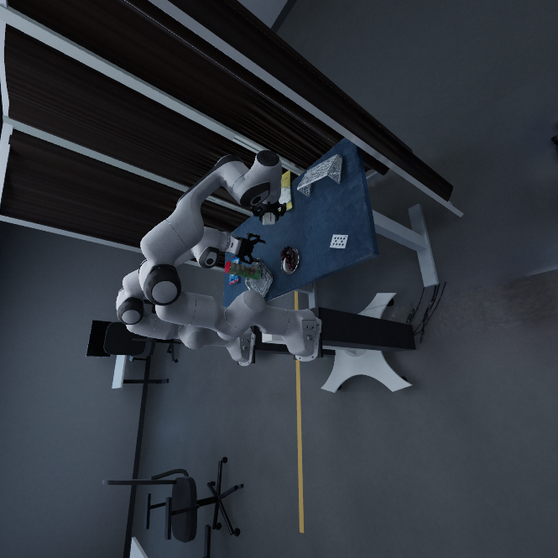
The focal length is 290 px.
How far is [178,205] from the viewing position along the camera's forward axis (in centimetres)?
86.1

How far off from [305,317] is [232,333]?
1.010 feet

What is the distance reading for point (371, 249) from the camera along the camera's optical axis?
108.0 centimetres

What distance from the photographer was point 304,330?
1.173 metres

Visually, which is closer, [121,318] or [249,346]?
[121,318]

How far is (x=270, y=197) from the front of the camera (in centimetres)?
98.7

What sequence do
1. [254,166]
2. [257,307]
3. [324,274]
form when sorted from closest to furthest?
[254,166] < [257,307] < [324,274]

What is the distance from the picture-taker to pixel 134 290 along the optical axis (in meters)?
1.186

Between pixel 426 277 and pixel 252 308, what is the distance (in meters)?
1.120

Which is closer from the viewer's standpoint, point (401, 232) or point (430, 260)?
point (401, 232)

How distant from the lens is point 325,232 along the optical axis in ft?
4.256

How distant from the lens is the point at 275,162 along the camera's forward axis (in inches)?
34.25

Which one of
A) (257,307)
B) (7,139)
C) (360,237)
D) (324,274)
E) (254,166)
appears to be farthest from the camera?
(7,139)

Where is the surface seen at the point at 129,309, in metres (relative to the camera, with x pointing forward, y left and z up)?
(1.157, 0.606, -0.123)

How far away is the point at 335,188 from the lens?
4.272 ft

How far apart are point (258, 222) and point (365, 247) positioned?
867 mm

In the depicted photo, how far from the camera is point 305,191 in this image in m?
1.477

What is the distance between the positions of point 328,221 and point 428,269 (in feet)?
2.384

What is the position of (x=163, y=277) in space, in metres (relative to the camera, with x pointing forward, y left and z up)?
(0.792, 0.319, 0.004)

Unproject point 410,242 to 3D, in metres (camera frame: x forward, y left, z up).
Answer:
(1.579, -0.701, 0.195)

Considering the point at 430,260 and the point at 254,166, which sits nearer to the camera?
the point at 254,166

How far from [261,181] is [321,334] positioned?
25.49 inches

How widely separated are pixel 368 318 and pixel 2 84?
1.947 metres
